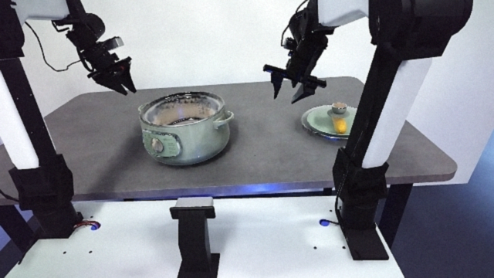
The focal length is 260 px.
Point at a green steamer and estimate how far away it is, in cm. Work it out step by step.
Location: (197, 122)
Opposite edges: (142, 135), (231, 121)
Size in pixels = √((231 - 142)² + (135 - 121)²) = 90 px
Real size ≈ 23.4 cm
Depth = focal length · real size / size in pixels = 260 · 23.4 / 90 = 67.6 cm
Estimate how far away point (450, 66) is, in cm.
126.6
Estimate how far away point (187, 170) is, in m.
0.70
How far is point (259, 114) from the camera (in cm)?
96.8
